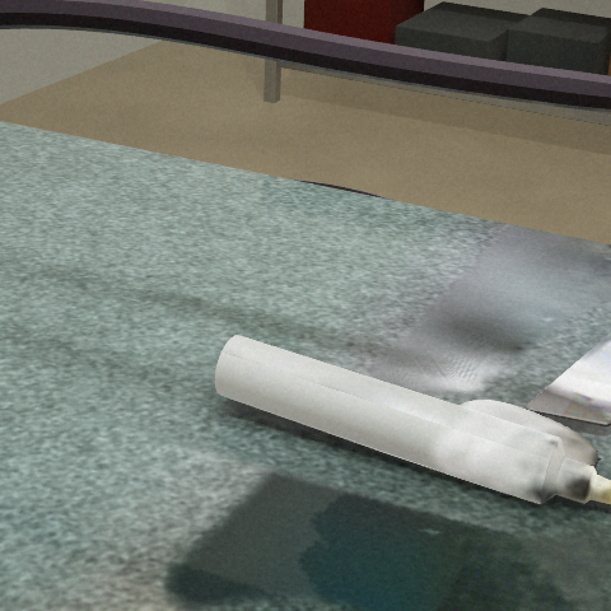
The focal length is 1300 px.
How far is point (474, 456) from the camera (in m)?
0.300
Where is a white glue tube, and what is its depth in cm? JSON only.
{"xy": [484, 453], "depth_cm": 29.9}
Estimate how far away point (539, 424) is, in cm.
31.8
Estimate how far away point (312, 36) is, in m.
0.312
